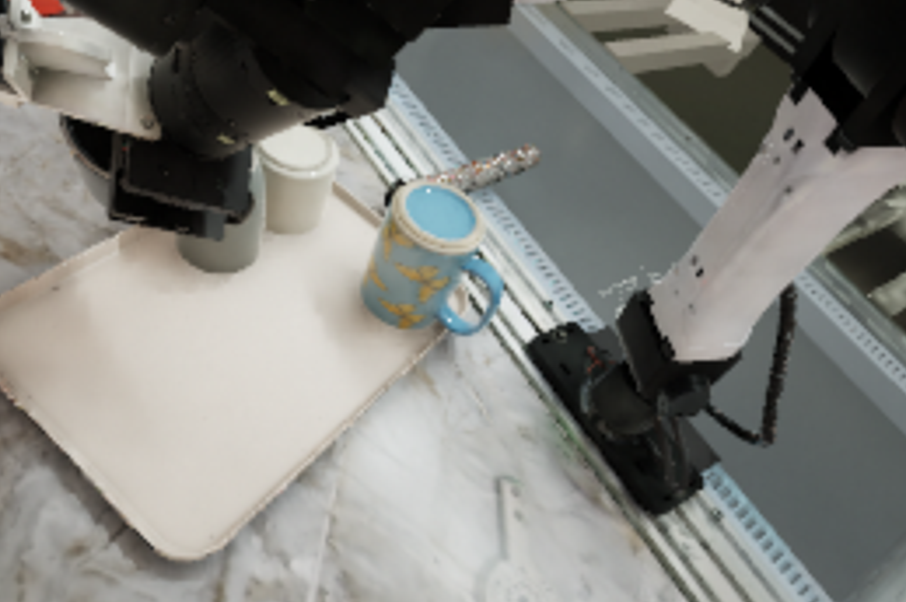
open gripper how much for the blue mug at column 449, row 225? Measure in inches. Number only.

4.6

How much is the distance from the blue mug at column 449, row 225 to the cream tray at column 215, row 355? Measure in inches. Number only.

8.9

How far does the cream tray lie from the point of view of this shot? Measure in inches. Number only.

20.4

